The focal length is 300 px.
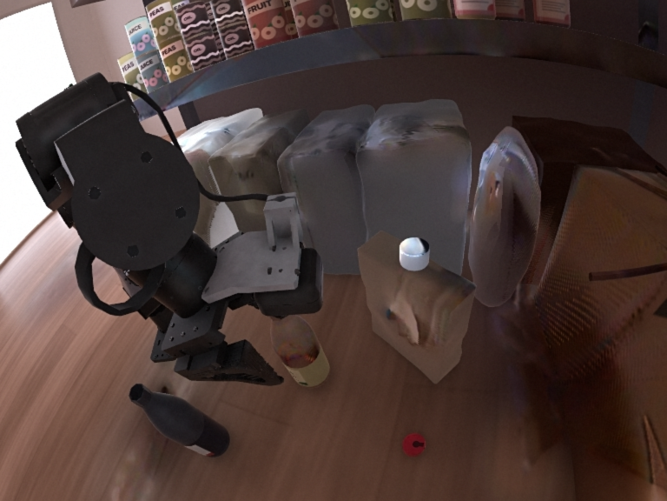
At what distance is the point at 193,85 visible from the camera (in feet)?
1.402

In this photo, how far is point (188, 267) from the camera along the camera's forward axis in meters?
0.183

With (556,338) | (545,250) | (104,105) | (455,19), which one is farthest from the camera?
(545,250)

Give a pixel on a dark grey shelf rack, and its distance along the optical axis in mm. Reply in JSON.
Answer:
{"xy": [476, 43], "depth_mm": 278}

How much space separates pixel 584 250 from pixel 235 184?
579mm

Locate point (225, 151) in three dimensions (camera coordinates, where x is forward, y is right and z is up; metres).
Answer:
(0.521, -0.204, 0.186)

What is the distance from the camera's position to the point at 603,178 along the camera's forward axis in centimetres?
25.4

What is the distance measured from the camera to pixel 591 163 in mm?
332

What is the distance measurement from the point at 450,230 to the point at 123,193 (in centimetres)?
46.9

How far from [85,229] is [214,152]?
0.496 metres

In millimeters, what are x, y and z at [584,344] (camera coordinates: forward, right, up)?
(282, 329, -122)

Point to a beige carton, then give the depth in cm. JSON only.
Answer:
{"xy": [410, 315], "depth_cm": 37.0}

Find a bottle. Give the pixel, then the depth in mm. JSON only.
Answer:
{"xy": [297, 350], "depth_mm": 378}

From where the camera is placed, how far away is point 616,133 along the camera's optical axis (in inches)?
15.55

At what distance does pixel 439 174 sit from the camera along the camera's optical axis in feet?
1.365

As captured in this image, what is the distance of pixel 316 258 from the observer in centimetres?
19.2

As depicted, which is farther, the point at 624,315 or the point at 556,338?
the point at 556,338

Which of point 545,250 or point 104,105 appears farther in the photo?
point 545,250

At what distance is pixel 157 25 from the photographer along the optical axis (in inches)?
15.69

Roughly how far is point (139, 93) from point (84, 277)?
184mm
